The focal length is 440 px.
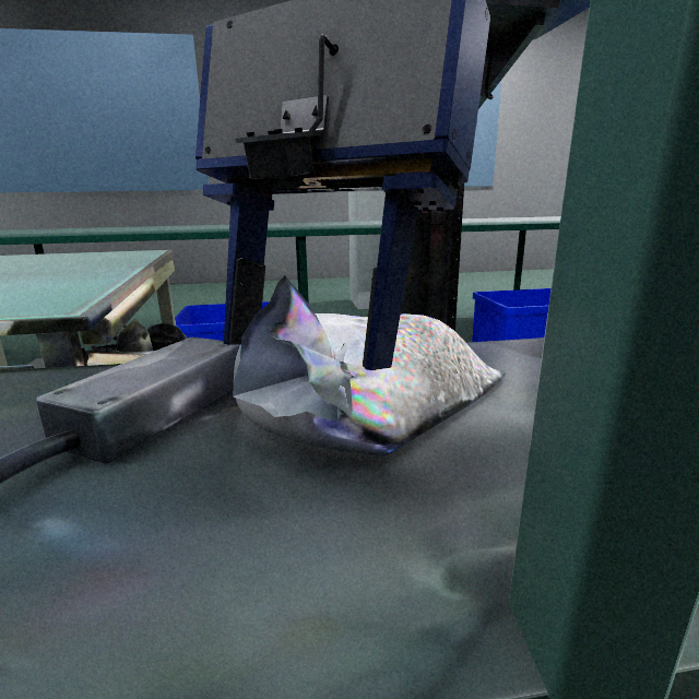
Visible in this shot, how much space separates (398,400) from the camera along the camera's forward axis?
0.940ft

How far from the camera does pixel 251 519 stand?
0.232 meters

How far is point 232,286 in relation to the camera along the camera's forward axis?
0.262 meters

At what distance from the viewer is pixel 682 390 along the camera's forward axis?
0.108m

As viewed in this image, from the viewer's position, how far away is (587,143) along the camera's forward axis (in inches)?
4.59

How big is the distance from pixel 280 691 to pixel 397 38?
267 mm

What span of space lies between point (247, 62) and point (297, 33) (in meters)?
0.034

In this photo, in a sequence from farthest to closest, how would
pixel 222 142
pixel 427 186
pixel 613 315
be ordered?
pixel 222 142
pixel 427 186
pixel 613 315

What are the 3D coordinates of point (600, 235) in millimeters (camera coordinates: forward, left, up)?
(112, -64, 29)

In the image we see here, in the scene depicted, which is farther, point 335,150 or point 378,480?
point 378,480

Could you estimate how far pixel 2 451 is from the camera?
0.984ft

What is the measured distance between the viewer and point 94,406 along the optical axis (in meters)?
0.276

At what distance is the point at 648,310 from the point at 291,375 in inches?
7.85

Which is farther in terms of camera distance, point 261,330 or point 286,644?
point 261,330

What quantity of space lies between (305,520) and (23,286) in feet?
2.079

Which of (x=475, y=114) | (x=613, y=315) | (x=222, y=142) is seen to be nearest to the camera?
(x=613, y=315)

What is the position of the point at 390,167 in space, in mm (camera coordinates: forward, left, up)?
(209, -19, 86)

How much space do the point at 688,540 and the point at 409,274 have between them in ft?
2.717

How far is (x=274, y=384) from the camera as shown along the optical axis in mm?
265

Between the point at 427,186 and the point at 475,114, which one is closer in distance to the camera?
the point at 427,186

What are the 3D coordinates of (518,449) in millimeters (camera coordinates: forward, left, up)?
(292, -112, -66)

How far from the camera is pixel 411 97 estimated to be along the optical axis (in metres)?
0.199

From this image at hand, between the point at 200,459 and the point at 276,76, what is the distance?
0.230m
